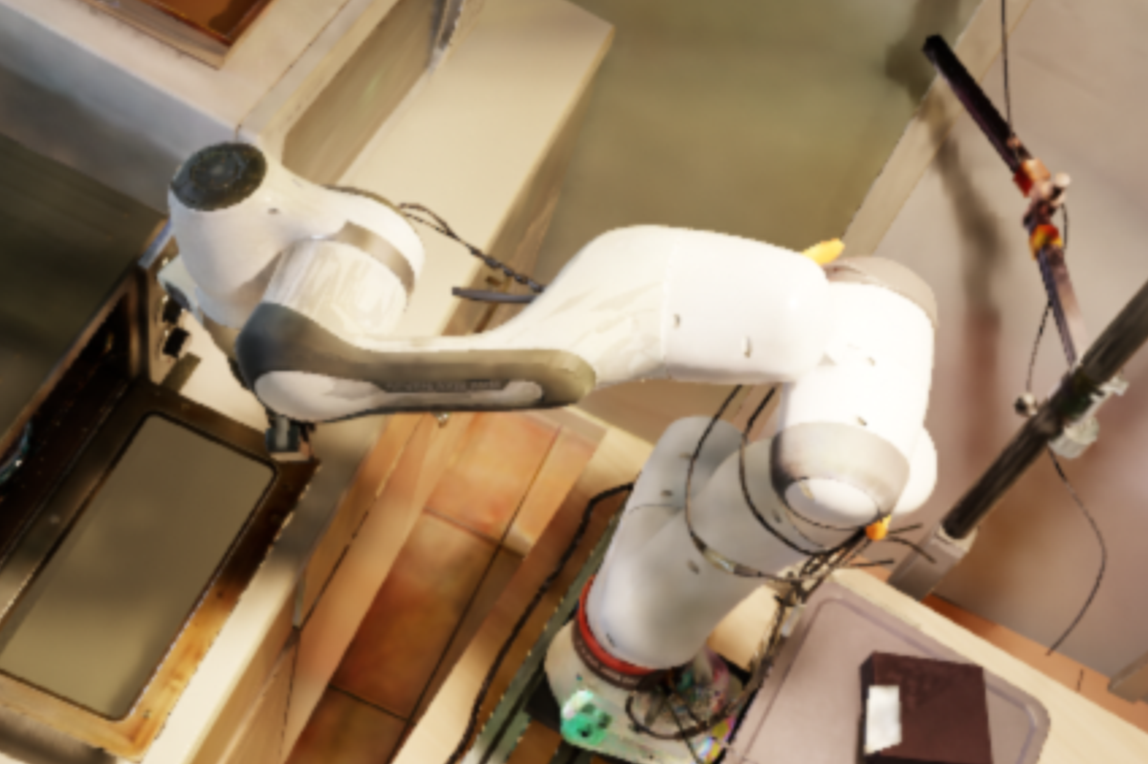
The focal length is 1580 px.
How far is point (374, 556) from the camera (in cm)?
219.9
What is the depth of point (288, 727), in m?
2.140
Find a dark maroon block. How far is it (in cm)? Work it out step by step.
Pixel: (951, 724)
Opposite edges: (861, 708), (987, 722)
Size in the image = √((987 − 861)² + (722 − 708)²) = 127 px
Actual size ≈ 13.9 cm
Depth = focal length × actual size / size in the image = 1580 × 13.9 / 127 = 172.9 cm
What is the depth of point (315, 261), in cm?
113.5
